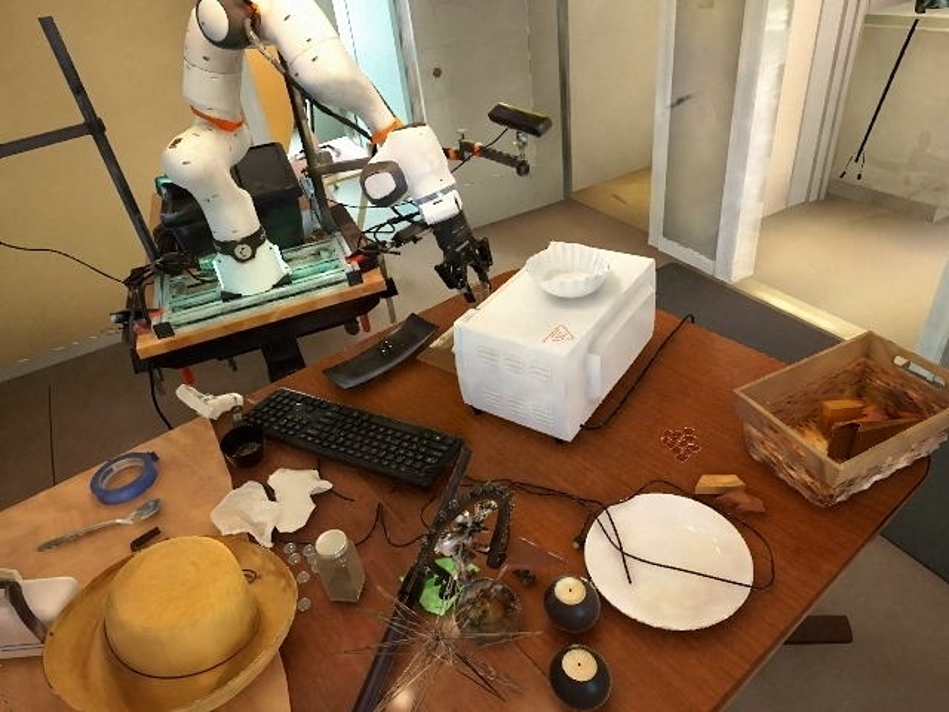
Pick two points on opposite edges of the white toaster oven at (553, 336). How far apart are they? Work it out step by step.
Actual size ≈ 42.4 cm
Opposite edges: (478, 415), (633, 255)
Size in pixels = √((633 − 478)² + (415 − 255)²) = 223 px
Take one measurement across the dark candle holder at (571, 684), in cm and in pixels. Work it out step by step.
Actual size ≈ 7.1 cm
Opposite edges: (548, 677), (610, 677)
Size in pixels = 610 − 548 = 62 px
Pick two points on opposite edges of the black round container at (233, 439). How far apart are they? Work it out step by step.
Actual size ≈ 7.7 cm
Opposite edges: (224, 454), (256, 425)
Size in pixels = √((256 − 224)² + (454 − 425)²) = 43 px
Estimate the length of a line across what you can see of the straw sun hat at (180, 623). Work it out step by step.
Actual size ≈ 31.0 cm
Opposite edges: (52, 623), (292, 623)
Size in pixels = 292 − 52 = 240 px
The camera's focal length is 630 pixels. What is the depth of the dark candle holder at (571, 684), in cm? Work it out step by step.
Distance = focal length × actual size ÷ size in pixels = 630 × 7.1 ÷ 62 = 72.1 cm
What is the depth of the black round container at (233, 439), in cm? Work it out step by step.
Distance = focal length × actual size ÷ size in pixels = 630 × 7.7 ÷ 43 = 112.8 cm
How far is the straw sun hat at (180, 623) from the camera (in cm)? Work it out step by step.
Distance = focal length × actual size ÷ size in pixels = 630 × 31.0 ÷ 240 = 81.4 cm
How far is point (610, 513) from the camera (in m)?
0.935
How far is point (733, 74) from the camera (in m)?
2.534
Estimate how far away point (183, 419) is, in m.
2.581
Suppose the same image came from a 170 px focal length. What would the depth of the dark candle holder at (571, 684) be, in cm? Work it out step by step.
Distance = focal length × actual size ÷ size in pixels = 170 × 7.1 ÷ 62 = 19.5 cm
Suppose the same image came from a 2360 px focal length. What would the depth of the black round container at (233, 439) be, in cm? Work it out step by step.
Distance = focal length × actual size ÷ size in pixels = 2360 × 7.7 ÷ 43 = 422.6 cm
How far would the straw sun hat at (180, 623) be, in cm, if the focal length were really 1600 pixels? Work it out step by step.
Distance = focal length × actual size ÷ size in pixels = 1600 × 31.0 ÷ 240 = 206.7 cm
